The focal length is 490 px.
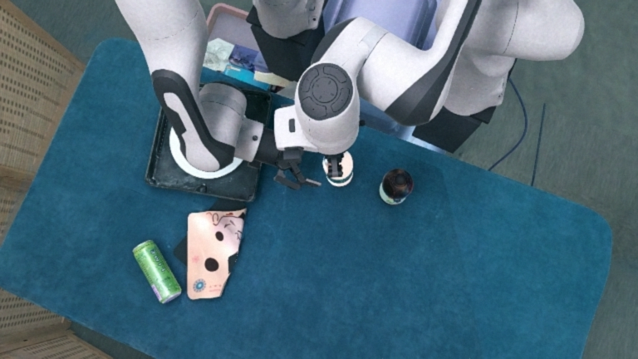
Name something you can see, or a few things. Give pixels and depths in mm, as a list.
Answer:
- green drink can (161, 287): 1145 mm
- dark brown drink bottle (391, 194): 1052 mm

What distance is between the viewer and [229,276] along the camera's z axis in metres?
1.194

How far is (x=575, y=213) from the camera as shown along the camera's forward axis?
116.6 centimetres

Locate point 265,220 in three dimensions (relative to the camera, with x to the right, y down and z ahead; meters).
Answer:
(-0.131, 0.101, 1.210)

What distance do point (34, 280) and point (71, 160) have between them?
0.309m

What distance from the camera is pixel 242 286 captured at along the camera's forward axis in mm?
1189

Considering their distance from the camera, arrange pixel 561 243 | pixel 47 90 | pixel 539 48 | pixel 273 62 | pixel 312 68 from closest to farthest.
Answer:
1. pixel 312 68
2. pixel 539 48
3. pixel 561 243
4. pixel 273 62
5. pixel 47 90

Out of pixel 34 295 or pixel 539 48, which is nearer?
pixel 539 48

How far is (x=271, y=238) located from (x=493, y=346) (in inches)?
22.54

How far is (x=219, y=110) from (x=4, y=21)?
34.82 inches

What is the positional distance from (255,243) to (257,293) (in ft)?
0.396

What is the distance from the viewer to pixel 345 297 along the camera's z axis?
3.837 ft

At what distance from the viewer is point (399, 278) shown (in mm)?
1168

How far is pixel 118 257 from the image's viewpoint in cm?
121.9

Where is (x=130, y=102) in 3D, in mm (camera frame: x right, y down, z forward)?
(-490, -199, 1282)

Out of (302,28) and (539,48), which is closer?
(539,48)

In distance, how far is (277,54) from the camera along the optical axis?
4.603ft

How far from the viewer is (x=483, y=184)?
119.1 centimetres
